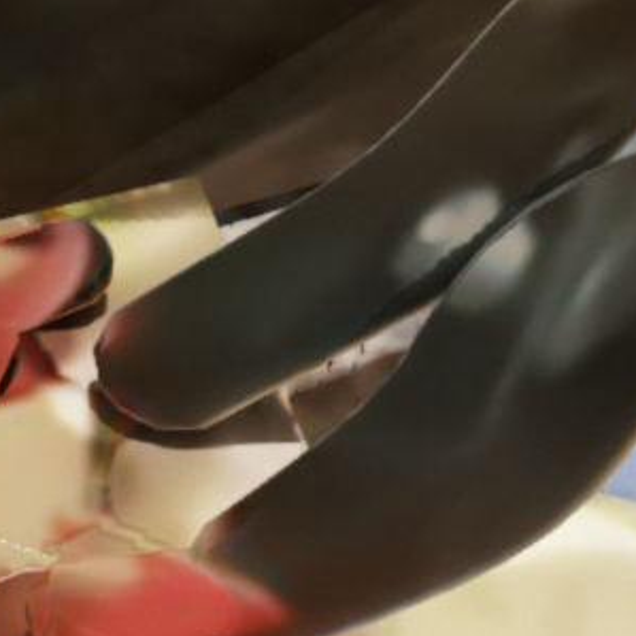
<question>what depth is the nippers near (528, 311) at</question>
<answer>It's roughly 39.7 cm from the lens.</answer>
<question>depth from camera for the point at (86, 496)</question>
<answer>Around 42.5 cm.</answer>
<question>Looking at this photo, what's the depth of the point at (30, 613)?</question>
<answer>Depth: 41.2 cm.</answer>
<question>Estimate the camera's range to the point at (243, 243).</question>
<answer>Depth: 41.5 cm.</answer>
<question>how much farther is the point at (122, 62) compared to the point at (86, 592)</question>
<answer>About 6.6 cm.</answer>
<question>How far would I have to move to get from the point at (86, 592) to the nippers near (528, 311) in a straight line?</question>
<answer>Estimated: 6.0 cm.</answer>
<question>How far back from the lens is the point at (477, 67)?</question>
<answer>Roughly 40.2 cm.</answer>
